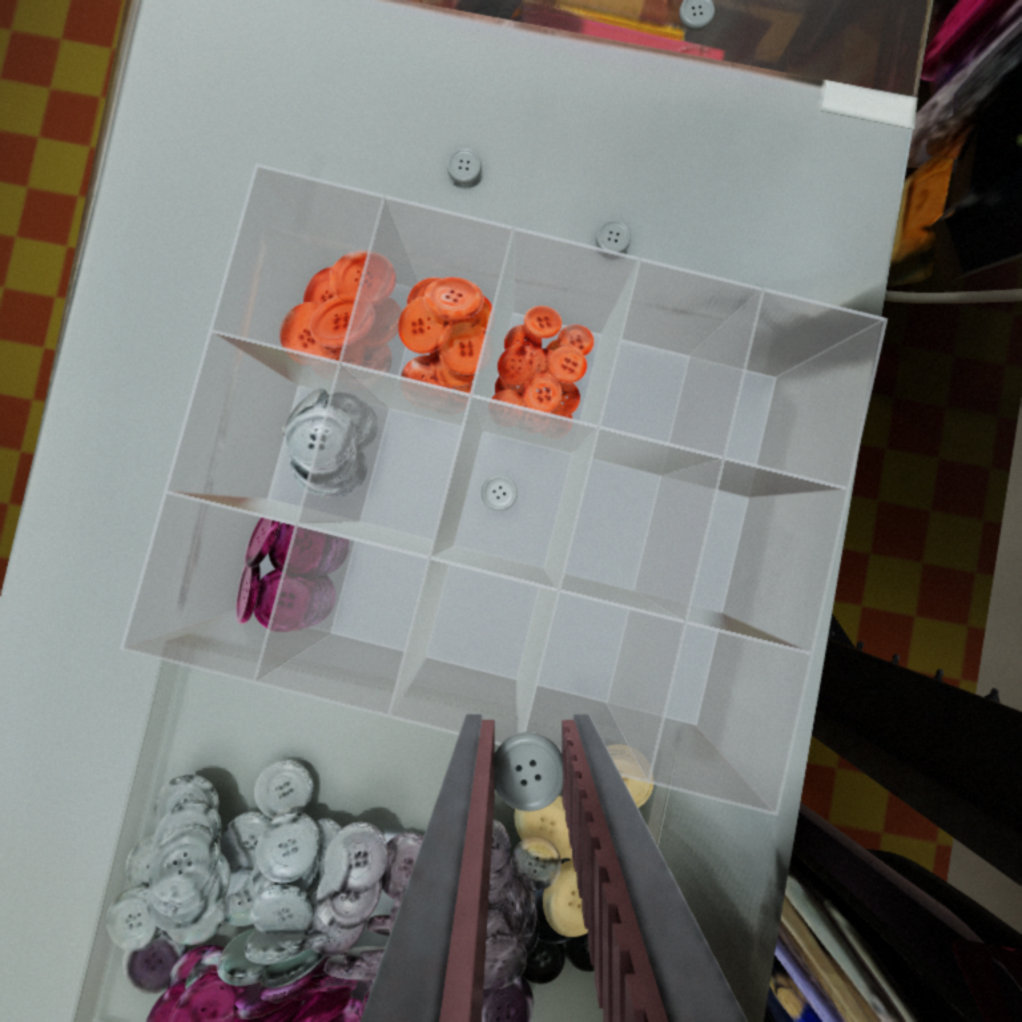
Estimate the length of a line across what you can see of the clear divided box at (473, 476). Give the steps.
True span ≈ 24.6 cm
Endpoints: (189, 404), (832, 567)
Span in pixels = √((832 - 189)² + (567 - 404)²) = 663 px
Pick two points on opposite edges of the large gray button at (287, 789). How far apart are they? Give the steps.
True span ≈ 2.7 cm
Endpoints: (254, 789), (312, 789)
Span in pixels = 312 - 254 = 58 px
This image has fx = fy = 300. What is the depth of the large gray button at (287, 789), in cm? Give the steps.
Depth = focal length × true span / span in pixels = 300 × 2.7 / 58 = 14.0 cm
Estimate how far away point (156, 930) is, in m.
0.137
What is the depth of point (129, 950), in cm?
13.7
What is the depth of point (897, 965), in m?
0.588
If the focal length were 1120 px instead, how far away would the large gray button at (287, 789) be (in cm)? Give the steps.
Depth = focal length × true span / span in pixels = 1120 × 2.7 / 58 = 52.1 cm
